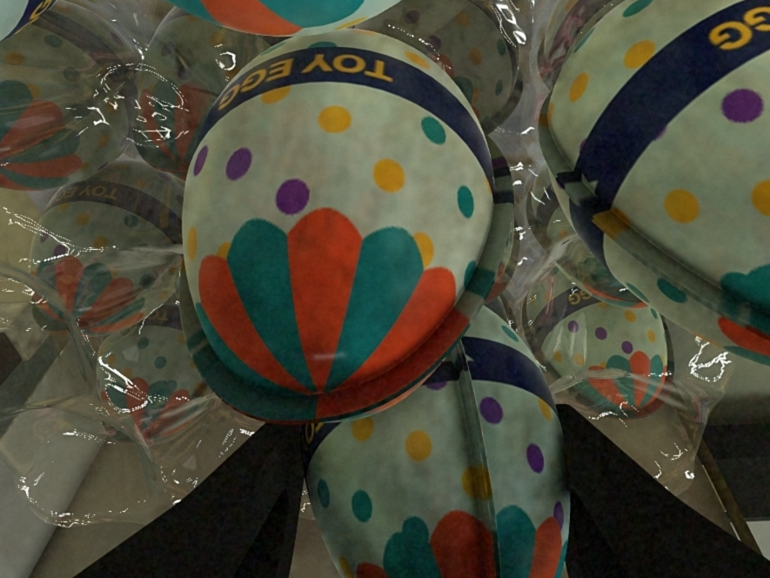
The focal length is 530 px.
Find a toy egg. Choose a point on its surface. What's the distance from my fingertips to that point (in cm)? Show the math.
Where the fingertips would meet: at (427, 428), depth ≈ 10.5 cm
Toy egg: at (391, 258), depth ≈ 5.7 cm
Ahead = object depth - fingertip depth = 5.7 - 10.5 = -4.8 cm
Right of the fingertips ≈ -0.5 cm
Down from the fingertips ≈ -3.6 cm
Distance = sqrt(ahead^2 + right^2 + down^2) = sqrt((-4.8)^2 + (-0.5)^2 + (-3.6)^2) = 6.0 cm
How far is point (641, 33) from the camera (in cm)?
7.2
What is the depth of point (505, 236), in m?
0.07
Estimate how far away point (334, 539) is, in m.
0.08
